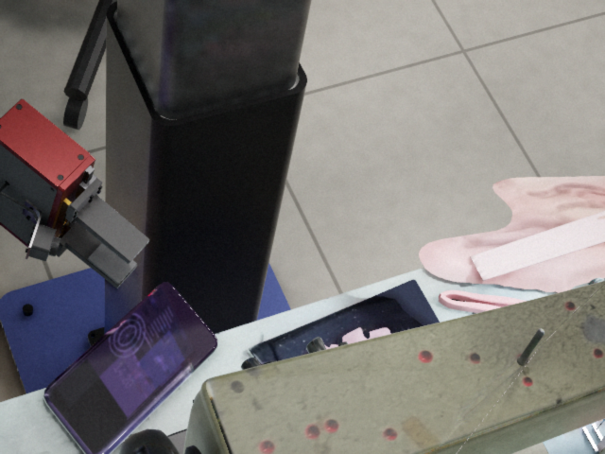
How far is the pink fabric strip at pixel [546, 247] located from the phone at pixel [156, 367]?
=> 0.4 meters
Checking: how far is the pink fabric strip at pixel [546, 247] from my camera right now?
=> 1.3 meters
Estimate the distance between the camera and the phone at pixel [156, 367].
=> 1.2 meters
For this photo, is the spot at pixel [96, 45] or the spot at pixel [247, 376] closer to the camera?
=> the spot at pixel [247, 376]
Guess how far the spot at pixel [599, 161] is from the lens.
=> 2.3 meters
